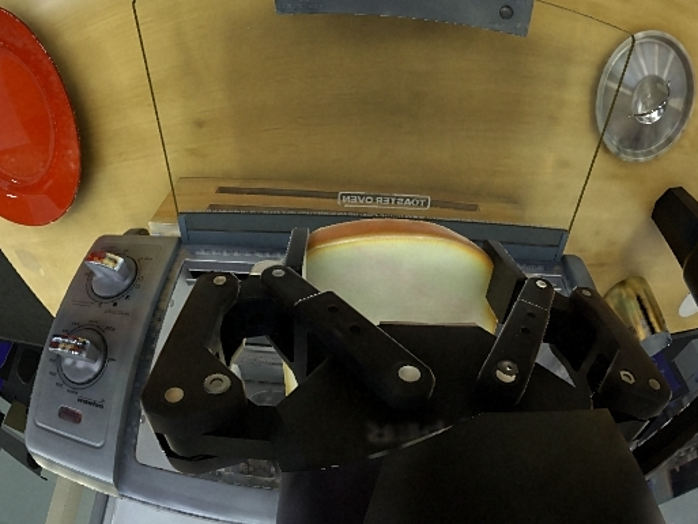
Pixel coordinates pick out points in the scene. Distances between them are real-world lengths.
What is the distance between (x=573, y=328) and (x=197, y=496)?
191mm

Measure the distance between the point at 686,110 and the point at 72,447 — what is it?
1.733 ft

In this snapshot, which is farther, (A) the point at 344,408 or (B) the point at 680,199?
(B) the point at 680,199

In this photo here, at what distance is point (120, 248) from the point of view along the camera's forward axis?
9.13 inches

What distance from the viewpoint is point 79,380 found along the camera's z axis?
0.546 ft

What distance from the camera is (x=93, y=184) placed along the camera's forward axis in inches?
11.53

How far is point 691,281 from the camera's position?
22.9 centimetres

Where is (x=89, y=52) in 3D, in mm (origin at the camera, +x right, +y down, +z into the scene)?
(-203, -168, 202)

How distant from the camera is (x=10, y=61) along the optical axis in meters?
0.190

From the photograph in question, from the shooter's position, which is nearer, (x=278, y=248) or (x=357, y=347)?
(x=357, y=347)

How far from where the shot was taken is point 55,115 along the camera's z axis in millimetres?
223

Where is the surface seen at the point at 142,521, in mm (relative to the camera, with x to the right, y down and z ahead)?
(-374, 489, 479)

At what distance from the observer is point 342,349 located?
0.274 ft

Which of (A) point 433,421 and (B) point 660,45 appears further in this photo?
(B) point 660,45

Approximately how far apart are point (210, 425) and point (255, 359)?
251 millimetres

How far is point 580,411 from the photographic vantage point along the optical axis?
0.044m

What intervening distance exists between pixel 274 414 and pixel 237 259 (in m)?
0.179
